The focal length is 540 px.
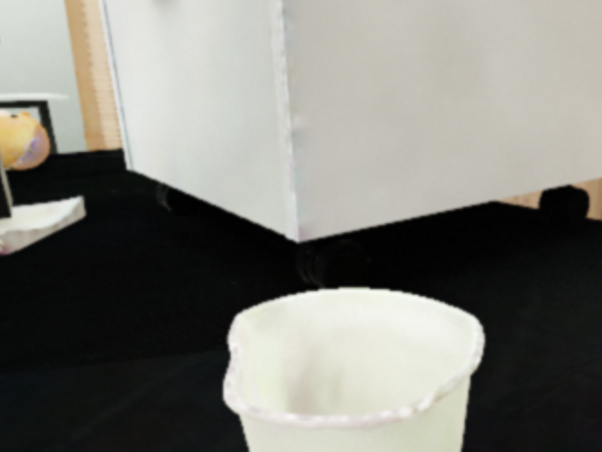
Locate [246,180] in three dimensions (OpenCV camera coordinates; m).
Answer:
(-0.034, -0.032, 0.403)

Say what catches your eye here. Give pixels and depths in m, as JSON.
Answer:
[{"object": "white notebook", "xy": [10, 240], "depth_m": 0.555}, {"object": "white cup", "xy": [319, 418], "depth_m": 0.113}]

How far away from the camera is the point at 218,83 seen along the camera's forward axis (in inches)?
16.23

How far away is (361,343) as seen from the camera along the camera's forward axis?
0.184 meters

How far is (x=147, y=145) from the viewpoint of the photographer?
1.957 ft

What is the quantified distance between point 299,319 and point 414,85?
0.775ft

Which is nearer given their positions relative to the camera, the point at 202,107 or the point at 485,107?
the point at 485,107

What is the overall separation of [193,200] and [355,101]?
35.6 cm

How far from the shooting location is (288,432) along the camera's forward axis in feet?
0.391

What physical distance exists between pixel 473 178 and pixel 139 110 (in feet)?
1.143

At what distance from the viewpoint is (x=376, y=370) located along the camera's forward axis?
0.605 feet

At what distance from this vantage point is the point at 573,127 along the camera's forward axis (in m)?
0.464

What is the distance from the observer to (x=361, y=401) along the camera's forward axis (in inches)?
7.41

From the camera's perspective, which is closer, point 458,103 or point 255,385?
point 255,385

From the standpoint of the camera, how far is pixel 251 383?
6.53 inches

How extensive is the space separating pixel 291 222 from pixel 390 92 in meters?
0.107

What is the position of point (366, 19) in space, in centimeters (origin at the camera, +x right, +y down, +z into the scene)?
(4.3, -12.6, 33.8)
